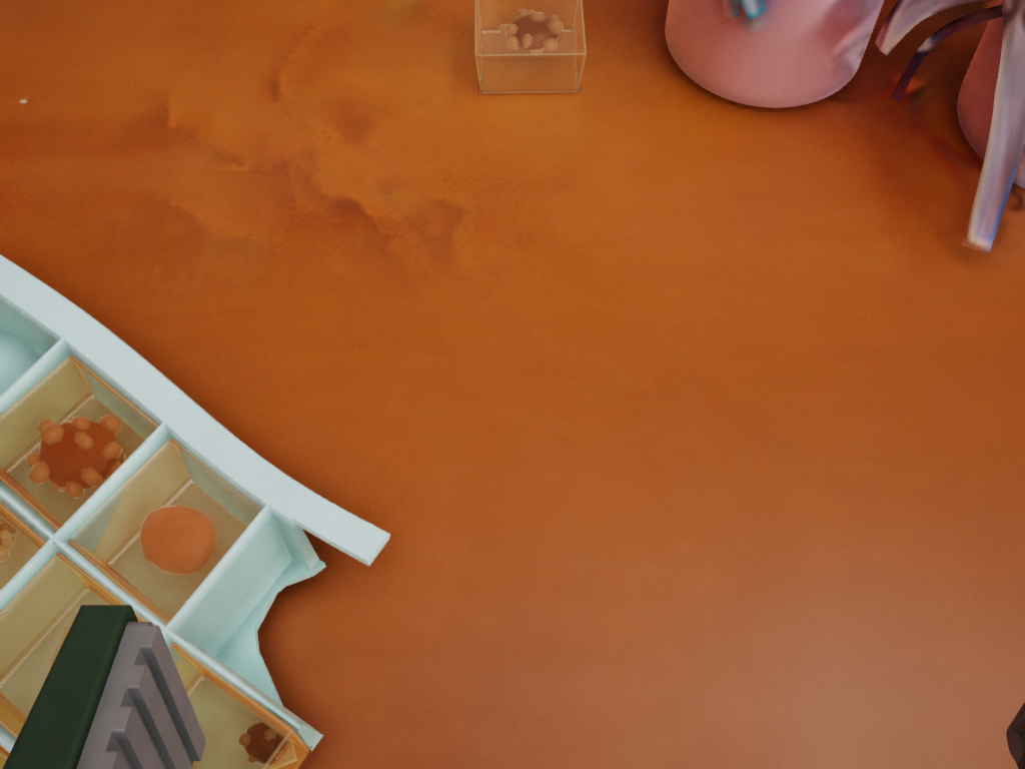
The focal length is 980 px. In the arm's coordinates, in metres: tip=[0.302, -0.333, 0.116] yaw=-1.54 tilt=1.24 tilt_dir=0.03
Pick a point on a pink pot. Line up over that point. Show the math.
Pink pot: pixel (993, 118)
Going straight down, the gripper lands at: (558, 733)
Error right in the image: about 0.109 m
Error up in the image: about 0.139 m
Image right, in the arm's axes = (cos(yaw), sin(yaw)) = (cos(-1.54), sin(-1.54)) = (0.031, -1.000)
Image up, in the arm's axes = (-sin(yaw), cos(yaw)) = (1.000, 0.031)
Move = error right * image right + error up * image up = 0.109 * (0.031, -1.000) + 0.139 * (1.000, 0.031) = (0.142, -0.105) m
New position = tip + move = (0.302, -0.333) + (0.142, -0.105) = (0.444, -0.438) m
Distance to move = sqrt(0.142^2 + (-0.105)^2) = 0.177 m
Lined up to begin with (within 0.02 m)? 0.177 >= 0.02, so no
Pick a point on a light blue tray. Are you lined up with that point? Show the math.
Light blue tray: pixel (248, 585)
Going straight down, the gripper lands at: (558, 733)
Error right in the image: about -0.063 m
Error up in the image: about 0.027 m
Image right, in the arm's axes = (cos(yaw), sin(yaw)) = (cos(-1.54), sin(-1.54)) = (0.031, -1.000)
Image up, in the arm's axes = (-sin(yaw), cos(yaw)) = (1.000, 0.031)
Move = error right * image right + error up * image up = -0.063 * (0.031, -1.000) + 0.027 * (1.000, 0.031) = (0.025, 0.064) m
New position = tip + move = (0.302, -0.333) + (0.025, 0.064) = (0.327, -0.269) m
Distance to move = sqrt(0.025^2 + 0.064^2) = 0.069 m
Lined up (within 0.02 m)? 0.069 >= 0.02, so no
